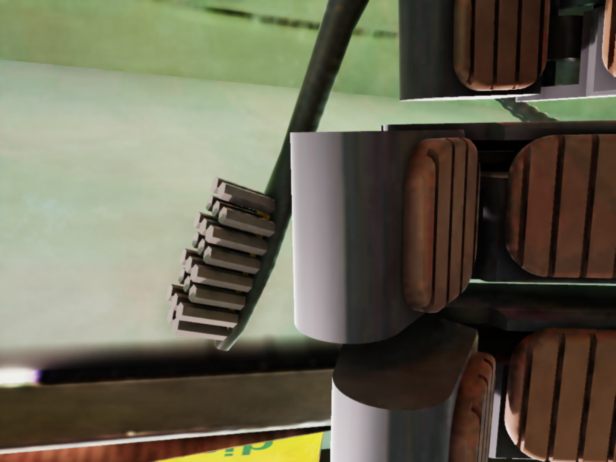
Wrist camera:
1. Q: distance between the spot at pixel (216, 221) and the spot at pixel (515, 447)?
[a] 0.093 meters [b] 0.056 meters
[b]
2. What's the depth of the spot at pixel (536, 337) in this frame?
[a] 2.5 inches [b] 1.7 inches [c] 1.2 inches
[a]
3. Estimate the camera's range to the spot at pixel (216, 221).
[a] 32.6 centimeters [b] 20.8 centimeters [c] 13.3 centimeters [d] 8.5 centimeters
[d]
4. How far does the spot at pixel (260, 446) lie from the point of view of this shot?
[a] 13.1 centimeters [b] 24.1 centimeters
[b]
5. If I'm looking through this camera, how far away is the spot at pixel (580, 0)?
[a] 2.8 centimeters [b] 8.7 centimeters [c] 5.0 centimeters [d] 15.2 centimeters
[b]
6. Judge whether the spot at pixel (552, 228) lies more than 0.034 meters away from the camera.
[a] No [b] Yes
[b]
